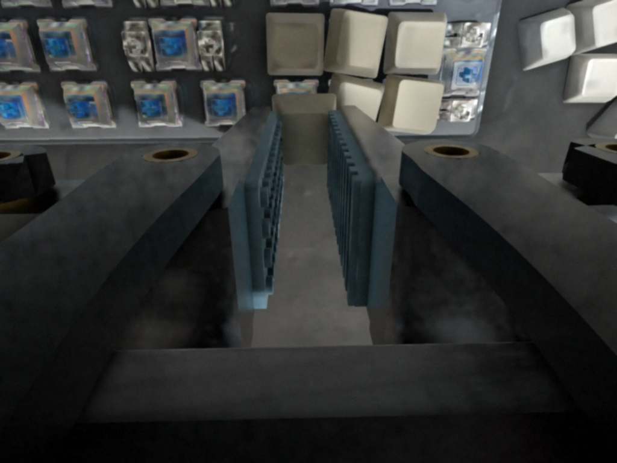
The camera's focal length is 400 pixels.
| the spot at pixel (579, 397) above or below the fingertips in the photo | below |
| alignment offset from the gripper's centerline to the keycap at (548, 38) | right by 4 in; up by 1 in |
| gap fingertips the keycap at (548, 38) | 4 in |
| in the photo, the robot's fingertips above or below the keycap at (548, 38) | below |
